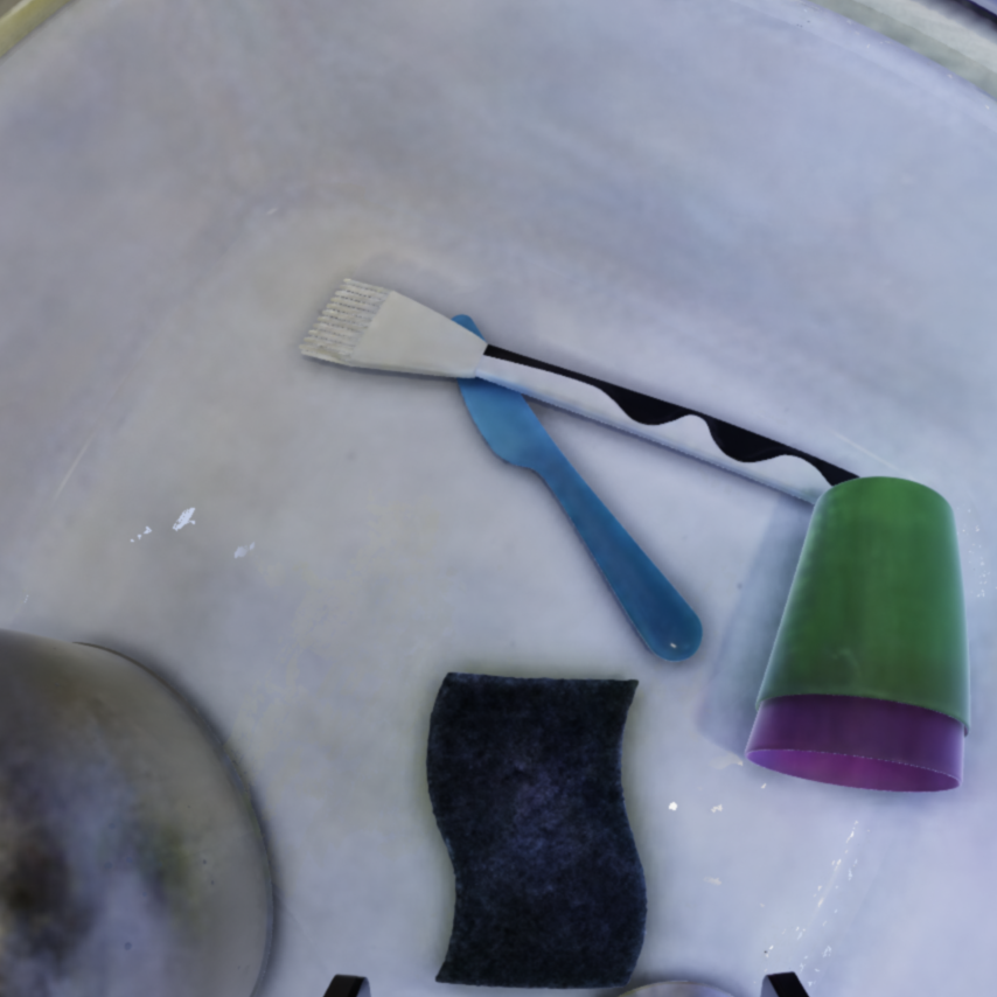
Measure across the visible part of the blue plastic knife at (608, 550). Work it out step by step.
Physical size ≈ 14.3 cm
Endpoints: (471, 378), (692, 655)
Size in the image = sqrt((692 - 471)^2 + (655 - 378)^2) = 354 px
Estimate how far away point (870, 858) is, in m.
0.215
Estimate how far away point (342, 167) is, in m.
0.286
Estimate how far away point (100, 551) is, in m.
0.245
